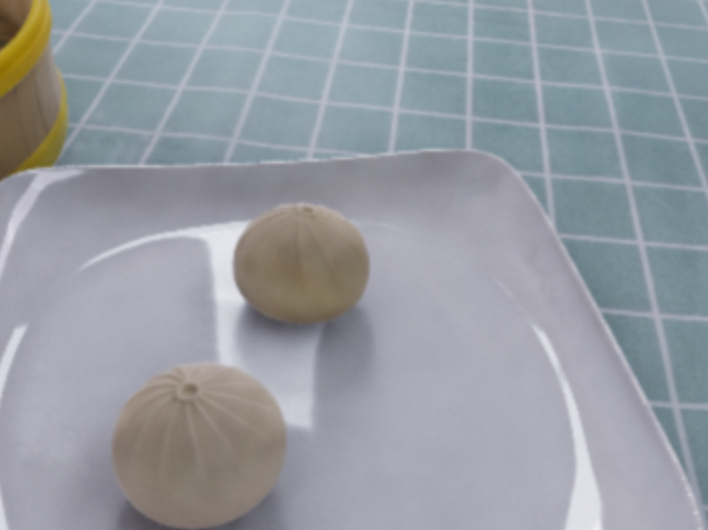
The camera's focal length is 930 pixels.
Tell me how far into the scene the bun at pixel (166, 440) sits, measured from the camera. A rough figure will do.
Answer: In this image, the depth of the bun at pixel (166, 440) is roughly 26 cm.
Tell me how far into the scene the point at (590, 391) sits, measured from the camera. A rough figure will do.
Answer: In this image, the depth of the point at (590, 391) is roughly 33 cm.
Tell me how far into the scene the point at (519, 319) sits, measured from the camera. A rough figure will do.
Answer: In this image, the depth of the point at (519, 319) is roughly 36 cm.
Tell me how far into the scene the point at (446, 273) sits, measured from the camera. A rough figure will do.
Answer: In this image, the depth of the point at (446, 273) is roughly 38 cm.
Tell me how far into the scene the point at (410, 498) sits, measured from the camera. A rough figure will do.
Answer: In this image, the depth of the point at (410, 498) is roughly 30 cm.
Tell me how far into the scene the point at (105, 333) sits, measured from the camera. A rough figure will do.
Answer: In this image, the depth of the point at (105, 333) is roughly 35 cm.
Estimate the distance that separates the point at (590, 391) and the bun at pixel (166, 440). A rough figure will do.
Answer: distance from the point at (590, 391) to the bun at pixel (166, 440) is roughly 15 cm
